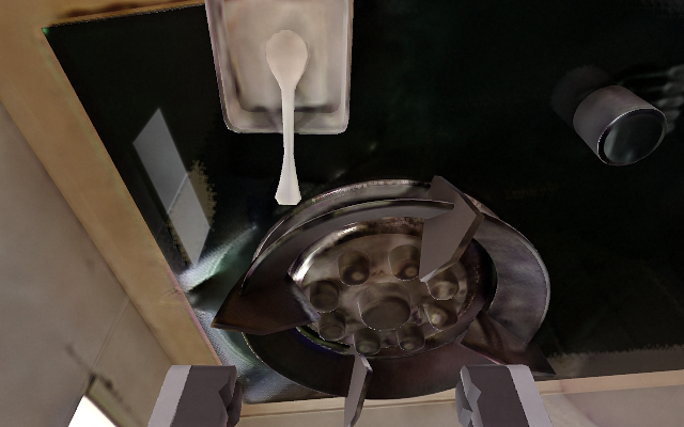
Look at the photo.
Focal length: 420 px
> How far from the tips of my gripper is the stove knob?
228 millimeters in a straight line.
> The gripper must shift which way to line up with the pan support near (526, 293), left or right?
The answer is right.
> Please report the distance between the fingertips and the white plastic spoon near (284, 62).
The fingertips are 167 millimeters from the white plastic spoon.
> How close are the fingertips to the spot at pixel (409, 123), distance-wise?
Looks like 201 millimeters.
> How far must the arm move sideways so the gripper is aligned with the spot at pixel (576, 345)?
Something like 241 millimeters to the right.
> What's the remaining forward stroke to the pan support near (526, 293)?
162 millimeters or so.
> How big is the sideways gap from the hand to the spot at pixel (641, 306), and which way?
281 millimeters to the right, approximately.
> Tell me the along-axis distance from the gripper's tips to the spot at pixel (576, 345).
Something like 205 millimeters.
